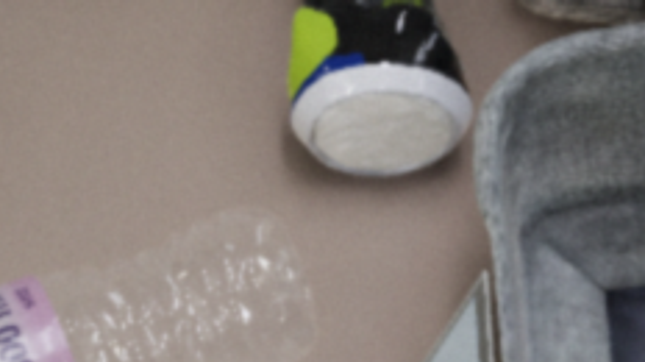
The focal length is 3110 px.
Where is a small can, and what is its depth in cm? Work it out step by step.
Position in the image: (348, 79)
Edge pixels: (289, 87), (466, 87)
Size in the image = 466 - 289 = 177 px
Actual size ≈ 5.4 cm
Depth = focal length * actual size / size in the image = 3110 * 5.4 / 177 = 94.9 cm
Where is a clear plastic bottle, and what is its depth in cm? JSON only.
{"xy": [82, 338], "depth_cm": 90.1}
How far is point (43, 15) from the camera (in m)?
1.02
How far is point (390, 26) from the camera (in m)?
0.95
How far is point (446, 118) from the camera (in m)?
0.96
